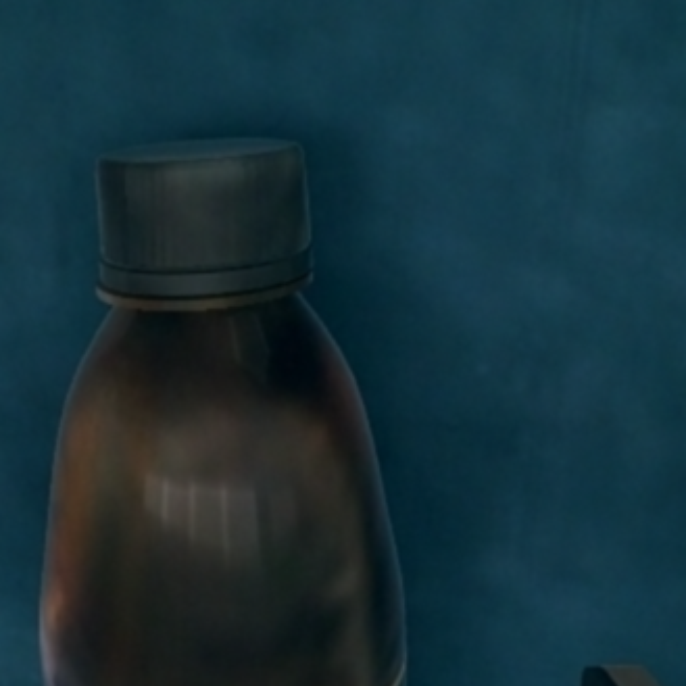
The range from the camera to the dark brown drink bottle at (159, 609) is 144 mm.
The picture puts the spot at (349, 645) at a depth of 152 mm.
As the crow flies, the spot at (203, 549) to the dark brown drink bottle at (159, 609) is 11 mm.
The spot at (301, 257) is at a depth of 151 mm.
Seen from the camera, the spot at (278, 320) lies at a depth of 150 mm.
The picture puts the spot at (203, 549) at a depth of 142 mm.
The range from the camera to the spot at (228, 476) is 142 mm.
